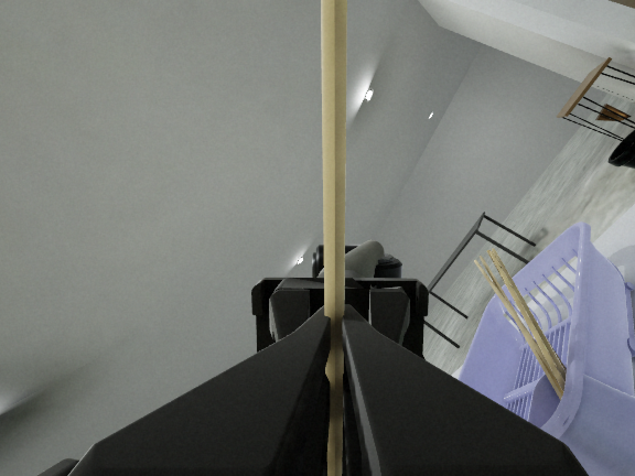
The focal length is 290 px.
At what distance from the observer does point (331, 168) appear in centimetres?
7.4

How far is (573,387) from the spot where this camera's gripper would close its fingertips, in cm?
27.9

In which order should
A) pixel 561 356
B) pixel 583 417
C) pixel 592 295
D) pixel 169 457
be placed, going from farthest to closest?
pixel 561 356 > pixel 592 295 > pixel 583 417 > pixel 169 457

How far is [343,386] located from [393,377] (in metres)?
0.046

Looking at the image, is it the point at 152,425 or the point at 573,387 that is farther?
the point at 573,387

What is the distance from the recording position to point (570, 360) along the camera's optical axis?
0.852 ft

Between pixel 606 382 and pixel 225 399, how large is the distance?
1.288ft

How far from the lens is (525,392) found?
16.97 inches

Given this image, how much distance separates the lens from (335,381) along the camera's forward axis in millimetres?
82

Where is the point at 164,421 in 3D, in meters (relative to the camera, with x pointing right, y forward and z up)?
(-0.016, 0.034, -0.020)

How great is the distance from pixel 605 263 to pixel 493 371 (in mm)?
261

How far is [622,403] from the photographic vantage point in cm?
24.3

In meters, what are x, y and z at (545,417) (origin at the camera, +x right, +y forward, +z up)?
(0.231, 0.273, -0.180)

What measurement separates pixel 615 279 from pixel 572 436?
27.2 centimetres

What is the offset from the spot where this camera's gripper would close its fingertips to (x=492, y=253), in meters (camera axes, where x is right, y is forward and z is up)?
(0.180, 0.191, 0.012)

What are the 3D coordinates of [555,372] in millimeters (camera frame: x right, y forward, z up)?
(230, 259, -129)

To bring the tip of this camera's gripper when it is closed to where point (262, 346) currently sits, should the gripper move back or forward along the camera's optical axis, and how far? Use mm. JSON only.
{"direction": "forward", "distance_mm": 80}

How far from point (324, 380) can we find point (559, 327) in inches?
22.55

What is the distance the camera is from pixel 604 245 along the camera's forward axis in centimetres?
50.6

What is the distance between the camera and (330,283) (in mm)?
79

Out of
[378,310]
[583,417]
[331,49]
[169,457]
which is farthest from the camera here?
[583,417]

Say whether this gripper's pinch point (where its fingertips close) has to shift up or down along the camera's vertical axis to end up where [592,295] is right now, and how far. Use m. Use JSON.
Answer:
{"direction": "down", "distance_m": 0.044}

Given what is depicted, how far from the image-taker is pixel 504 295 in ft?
1.063

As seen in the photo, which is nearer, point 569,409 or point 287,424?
point 287,424

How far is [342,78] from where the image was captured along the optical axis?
0.071 m
